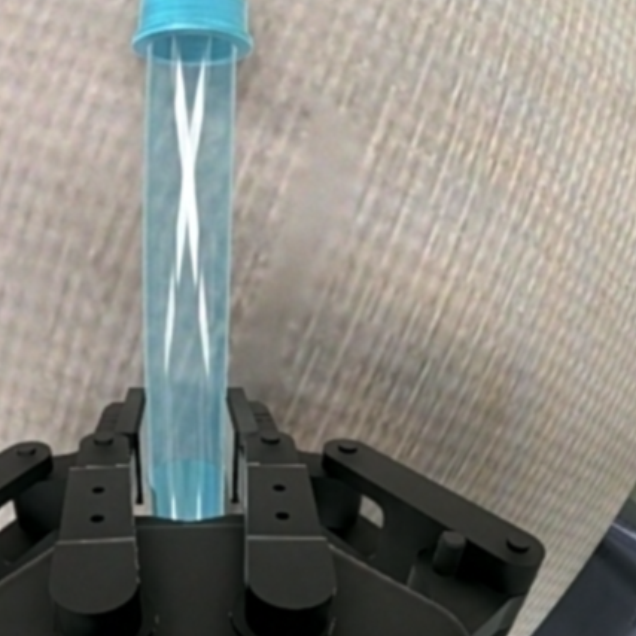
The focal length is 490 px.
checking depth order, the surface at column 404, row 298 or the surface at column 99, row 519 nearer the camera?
surface at column 99, row 519
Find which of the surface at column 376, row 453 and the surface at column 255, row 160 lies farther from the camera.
surface at column 255, row 160
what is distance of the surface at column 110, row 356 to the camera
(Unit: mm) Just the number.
172
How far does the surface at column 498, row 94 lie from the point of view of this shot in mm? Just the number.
192
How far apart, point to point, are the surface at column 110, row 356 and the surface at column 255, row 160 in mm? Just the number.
92
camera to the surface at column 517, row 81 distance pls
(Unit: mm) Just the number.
193
